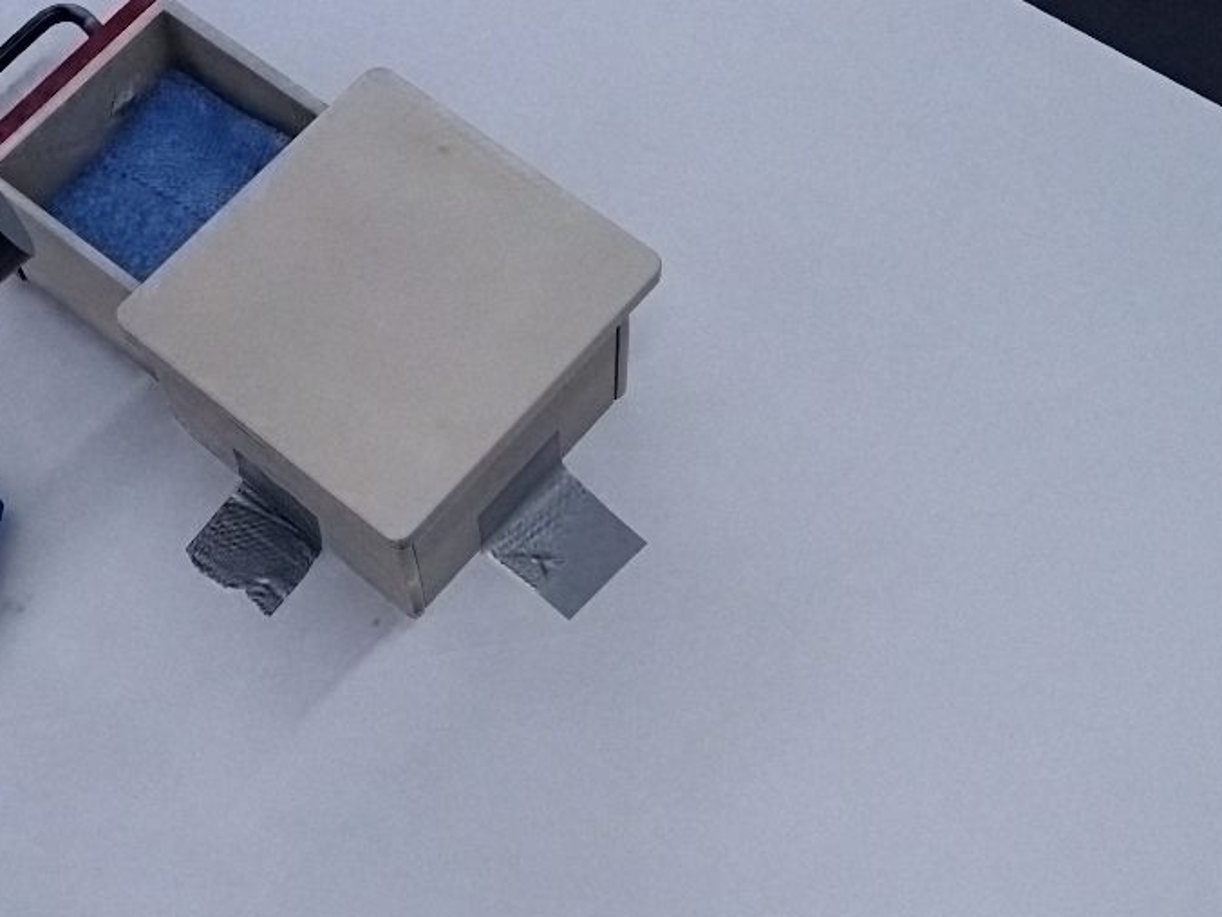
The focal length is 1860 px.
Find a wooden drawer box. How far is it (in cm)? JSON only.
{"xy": [335, 286], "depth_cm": 69.7}
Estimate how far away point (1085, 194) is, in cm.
80.4
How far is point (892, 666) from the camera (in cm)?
71.9
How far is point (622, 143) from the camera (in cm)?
83.8
